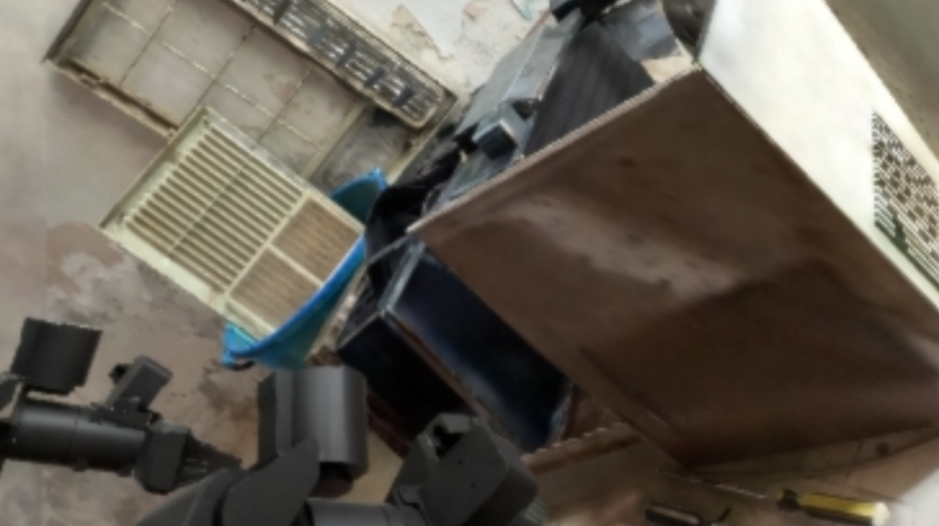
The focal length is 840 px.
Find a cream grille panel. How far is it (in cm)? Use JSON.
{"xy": [256, 248], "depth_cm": 114.2}
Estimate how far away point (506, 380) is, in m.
0.840
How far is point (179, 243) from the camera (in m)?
1.113
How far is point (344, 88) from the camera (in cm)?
114.8
